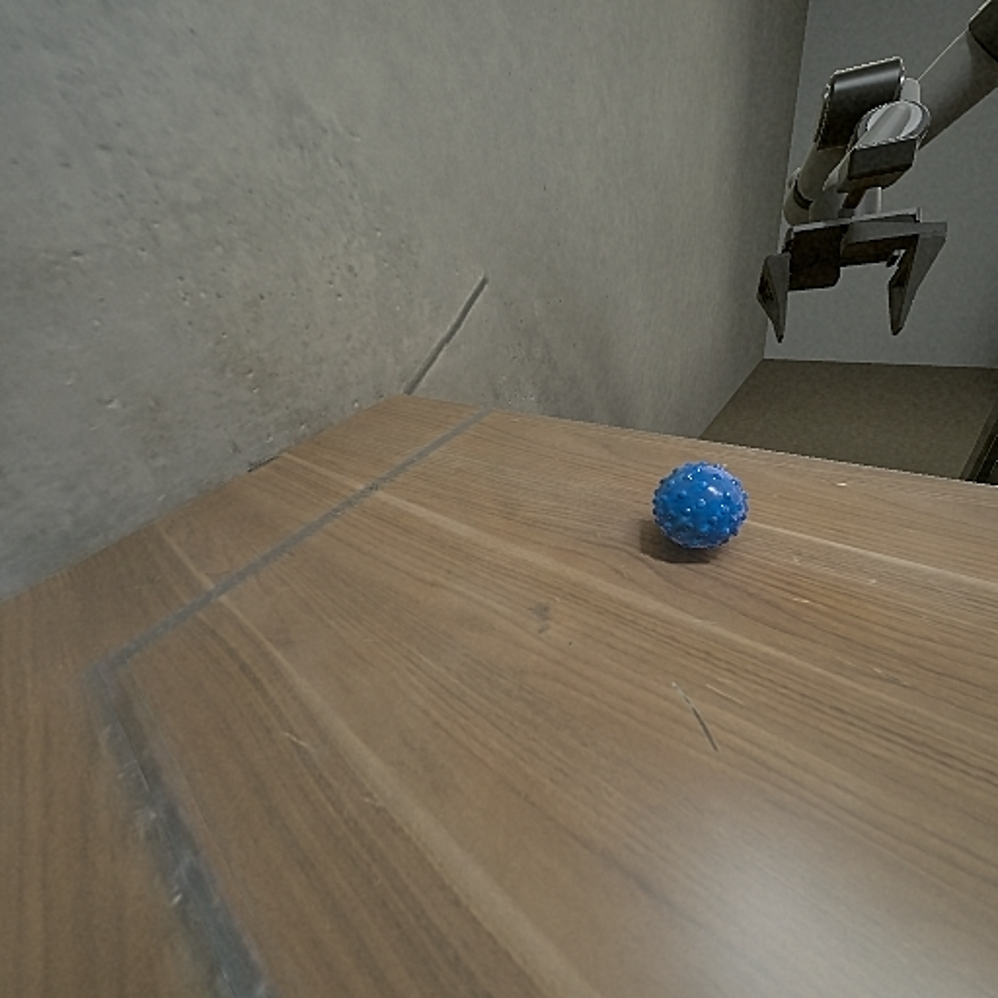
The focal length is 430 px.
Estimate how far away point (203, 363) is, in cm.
53.0
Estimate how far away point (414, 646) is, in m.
0.295
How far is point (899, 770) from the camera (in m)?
0.188
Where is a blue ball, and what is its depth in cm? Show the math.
Position in the image: (698, 511)
Edges: (696, 547), (703, 462)
Size in pixels = √((703 − 696)² + (547 − 462)²) = 85 px
Real size ≈ 5.9 cm
Depth = focal length × real size / size in pixels = 430 × 5.9 / 85 = 29.8 cm
